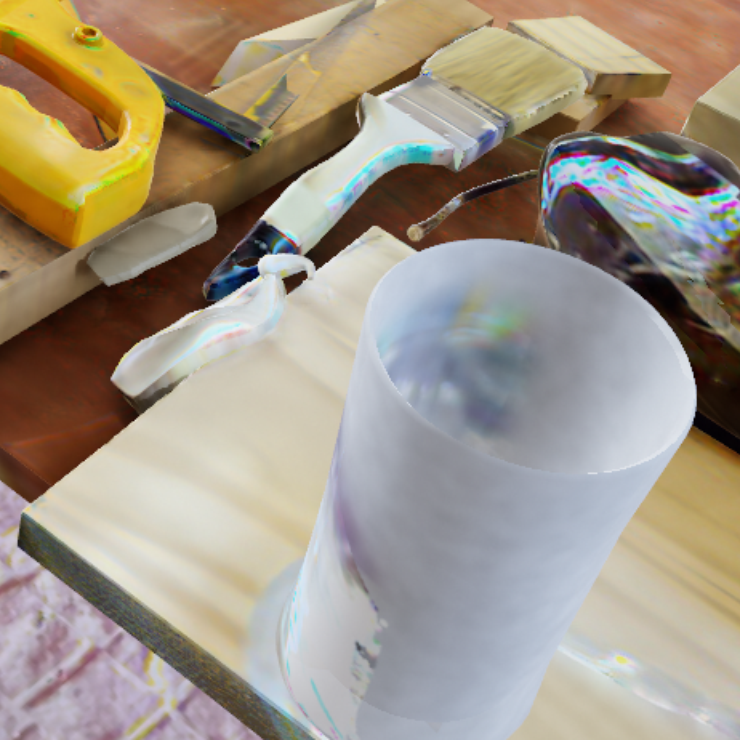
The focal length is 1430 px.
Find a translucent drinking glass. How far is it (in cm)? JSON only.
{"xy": [380, 631], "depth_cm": 34.5}
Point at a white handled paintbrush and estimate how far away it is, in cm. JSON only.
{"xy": [478, 93], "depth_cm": 61.3}
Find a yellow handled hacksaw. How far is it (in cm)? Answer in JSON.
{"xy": [39, 180], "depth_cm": 48.1}
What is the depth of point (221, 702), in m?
0.403
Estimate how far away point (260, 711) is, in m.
0.394
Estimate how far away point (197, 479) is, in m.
0.442
